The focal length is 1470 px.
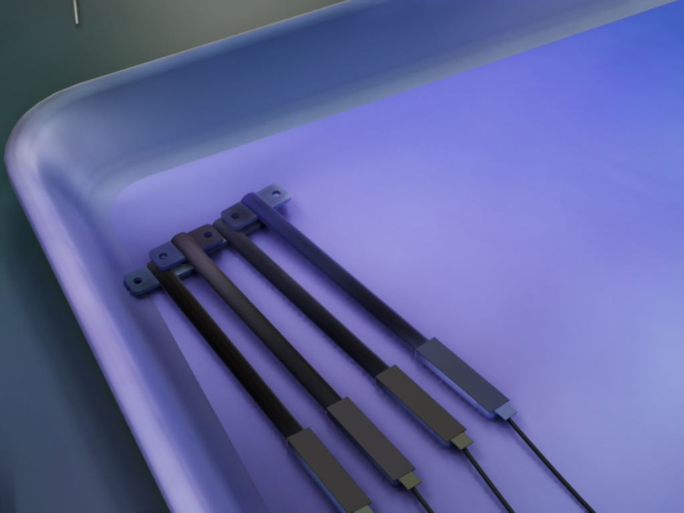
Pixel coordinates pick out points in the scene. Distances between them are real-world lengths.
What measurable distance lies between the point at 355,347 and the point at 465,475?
4.2 centimetres

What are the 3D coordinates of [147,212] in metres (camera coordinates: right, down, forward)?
(-0.050, -0.012, 0.381)

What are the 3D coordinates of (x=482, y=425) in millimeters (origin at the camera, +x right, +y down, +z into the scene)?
(31, 37, 322)

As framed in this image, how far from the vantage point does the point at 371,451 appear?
0.313 meters

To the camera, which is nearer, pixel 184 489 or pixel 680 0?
pixel 184 489

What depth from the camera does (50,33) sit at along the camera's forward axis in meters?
0.449

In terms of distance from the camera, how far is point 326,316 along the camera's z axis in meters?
0.344

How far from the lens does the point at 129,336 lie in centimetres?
33.1

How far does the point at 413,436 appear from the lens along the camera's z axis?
1.053 feet

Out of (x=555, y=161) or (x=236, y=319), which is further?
(x=555, y=161)

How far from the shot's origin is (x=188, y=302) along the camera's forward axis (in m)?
0.350

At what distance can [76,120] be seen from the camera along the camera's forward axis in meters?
0.386

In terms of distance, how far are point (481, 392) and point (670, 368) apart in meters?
0.044

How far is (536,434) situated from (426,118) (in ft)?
0.379

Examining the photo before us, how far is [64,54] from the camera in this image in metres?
0.441

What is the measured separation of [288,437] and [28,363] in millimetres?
71

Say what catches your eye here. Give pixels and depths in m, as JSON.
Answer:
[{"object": "black rod", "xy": [385, 466], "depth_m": 0.310}]

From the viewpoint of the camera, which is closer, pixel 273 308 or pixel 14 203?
pixel 273 308
